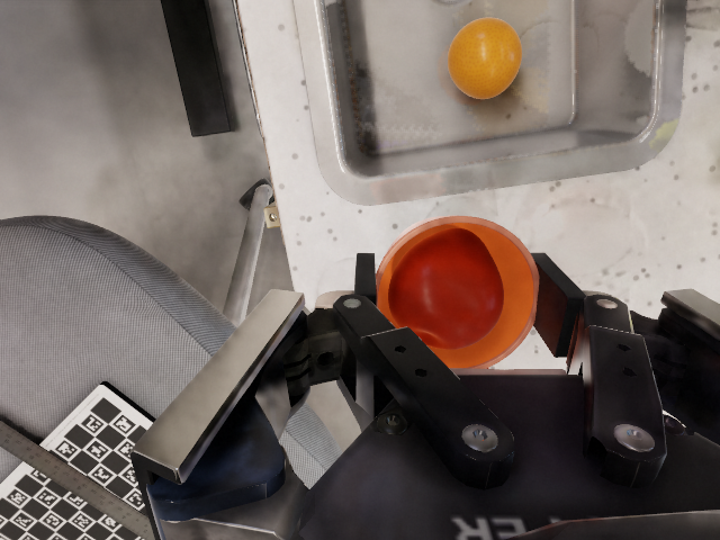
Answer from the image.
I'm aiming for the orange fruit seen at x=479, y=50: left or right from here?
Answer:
Easy: right.
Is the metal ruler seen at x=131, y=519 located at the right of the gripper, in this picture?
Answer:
No.
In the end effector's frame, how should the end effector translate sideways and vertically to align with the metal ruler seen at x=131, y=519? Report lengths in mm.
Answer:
In gripper coordinates, pointing the fingers straight at the metal ruler seen at x=131, y=519 calls for a shift of 256 millimeters left and 329 millimeters down.
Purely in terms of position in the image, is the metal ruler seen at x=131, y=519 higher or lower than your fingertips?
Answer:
The metal ruler seen at x=131, y=519 is lower in the image.
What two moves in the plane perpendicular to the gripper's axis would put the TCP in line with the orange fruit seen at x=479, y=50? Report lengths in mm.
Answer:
Move the gripper 31 millimeters right and 77 millimeters up.
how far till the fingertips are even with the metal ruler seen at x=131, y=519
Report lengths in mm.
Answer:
Roughly 121 millimeters.
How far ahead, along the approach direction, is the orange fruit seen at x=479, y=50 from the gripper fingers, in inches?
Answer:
4.6 inches more.
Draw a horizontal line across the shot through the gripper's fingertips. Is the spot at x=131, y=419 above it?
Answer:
No.
